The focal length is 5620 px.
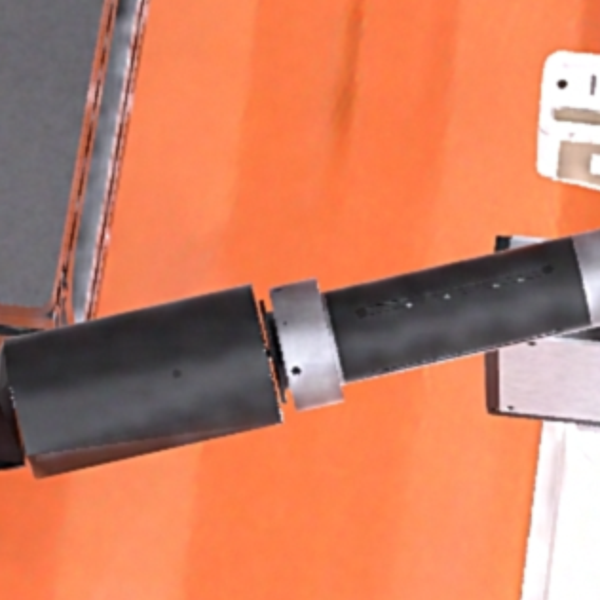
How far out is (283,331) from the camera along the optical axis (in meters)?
2.05

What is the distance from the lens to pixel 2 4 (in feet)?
7.72

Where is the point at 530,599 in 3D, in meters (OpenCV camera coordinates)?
(0.097, 0.126, 2.366)

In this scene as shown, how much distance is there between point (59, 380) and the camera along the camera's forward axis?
6.717 ft

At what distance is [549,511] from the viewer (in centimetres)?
239.1

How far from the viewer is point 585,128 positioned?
2355 millimetres

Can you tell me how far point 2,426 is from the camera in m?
2.07

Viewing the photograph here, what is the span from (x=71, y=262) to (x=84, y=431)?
0.30 metres

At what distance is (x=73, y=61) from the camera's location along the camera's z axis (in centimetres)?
234.0

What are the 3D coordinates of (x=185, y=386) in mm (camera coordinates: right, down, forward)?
(-42, 31, 2047)

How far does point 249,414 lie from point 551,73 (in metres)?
0.37

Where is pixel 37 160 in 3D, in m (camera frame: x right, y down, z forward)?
(-0.109, -0.058, 2.322)

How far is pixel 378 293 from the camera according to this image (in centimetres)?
205.9

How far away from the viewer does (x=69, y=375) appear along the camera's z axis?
2048mm
